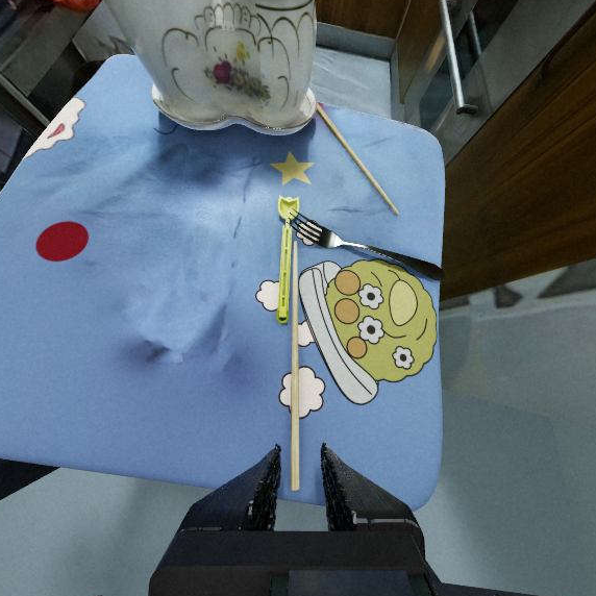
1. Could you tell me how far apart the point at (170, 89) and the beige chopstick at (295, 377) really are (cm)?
Close to 30.9 cm.
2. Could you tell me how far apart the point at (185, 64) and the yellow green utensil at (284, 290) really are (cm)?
Close to 22.6 cm.
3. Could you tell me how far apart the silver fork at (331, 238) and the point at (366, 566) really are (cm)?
Close to 21.9 cm.
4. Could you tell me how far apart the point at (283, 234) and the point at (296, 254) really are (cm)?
Close to 2.6 cm.
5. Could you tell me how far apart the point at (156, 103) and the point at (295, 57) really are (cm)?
Close to 16.6 cm.
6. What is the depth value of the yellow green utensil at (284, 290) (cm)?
Its depth is about 20.4 cm.
